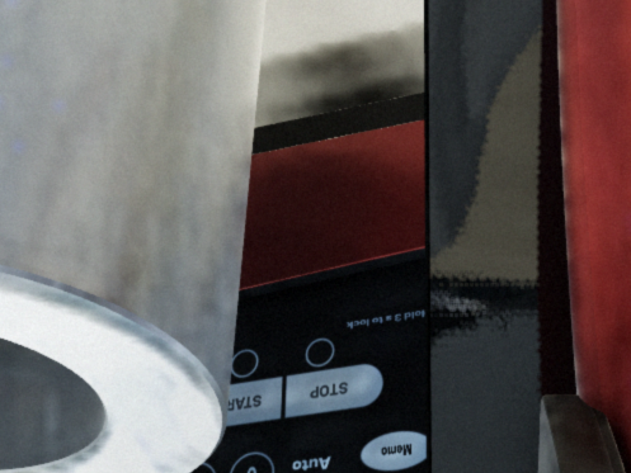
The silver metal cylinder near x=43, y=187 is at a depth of 9.0 inches.
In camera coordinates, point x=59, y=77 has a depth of 9.4 inches.
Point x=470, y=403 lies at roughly 8.2 inches from the camera.
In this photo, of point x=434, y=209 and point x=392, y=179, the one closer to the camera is point x=434, y=209.
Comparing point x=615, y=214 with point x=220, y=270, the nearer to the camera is point x=615, y=214.
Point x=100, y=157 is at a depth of 9.3 inches.
